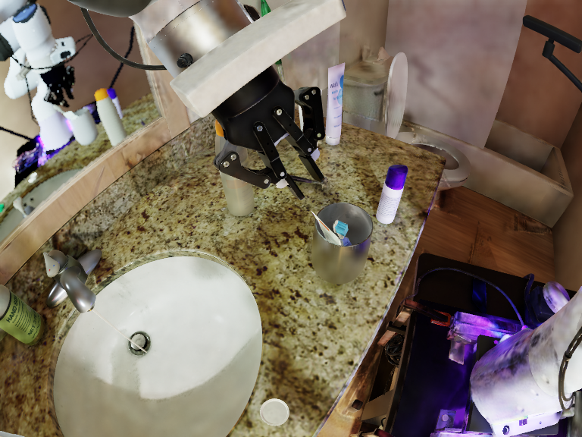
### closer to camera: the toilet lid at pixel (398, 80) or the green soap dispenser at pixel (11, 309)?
the green soap dispenser

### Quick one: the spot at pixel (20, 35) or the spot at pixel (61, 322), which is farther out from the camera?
the spot at pixel (61, 322)

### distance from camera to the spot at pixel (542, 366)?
22.5 cm

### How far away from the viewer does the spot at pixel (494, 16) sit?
104.1 cm

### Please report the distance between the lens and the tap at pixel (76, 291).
35.3 cm

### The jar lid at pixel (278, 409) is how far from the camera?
32.0 cm

